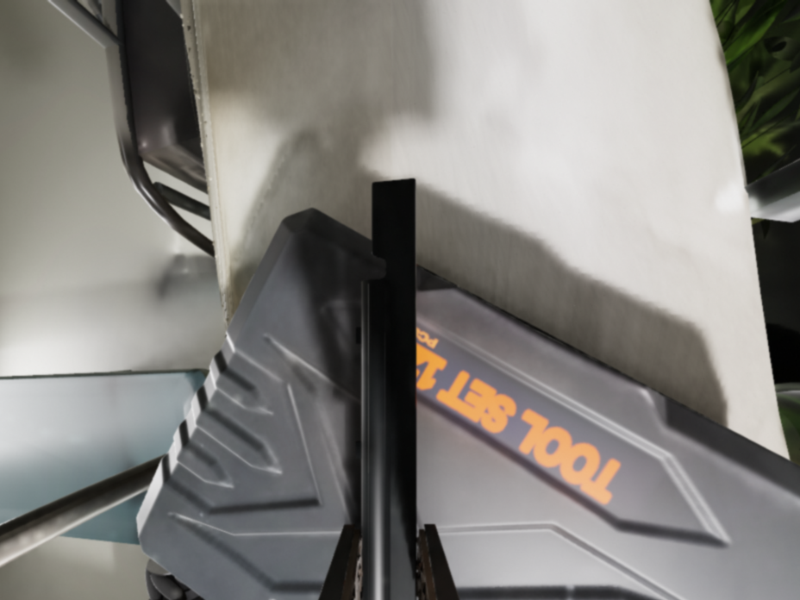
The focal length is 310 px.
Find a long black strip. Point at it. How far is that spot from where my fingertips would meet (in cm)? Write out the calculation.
Where the fingertips would meet: pixel (389, 561), depth ≈ 11.0 cm
Long black strip: pixel (384, 527), depth ≈ 10.7 cm
Forward = object depth - fingertip depth = 10.7 - 11.0 = -0.3 cm
Right of the fingertips ≈ -0.2 cm
Down from the fingertips ≈ -1.5 cm
Straight-line distance = sqrt(forward^2 + right^2 + down^2) = sqrt((-0.3)^2 + (-0.2)^2 + (-1.5)^2) = 1.5 cm
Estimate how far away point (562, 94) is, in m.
0.209
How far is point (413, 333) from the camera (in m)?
0.107
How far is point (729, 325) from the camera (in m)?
0.189
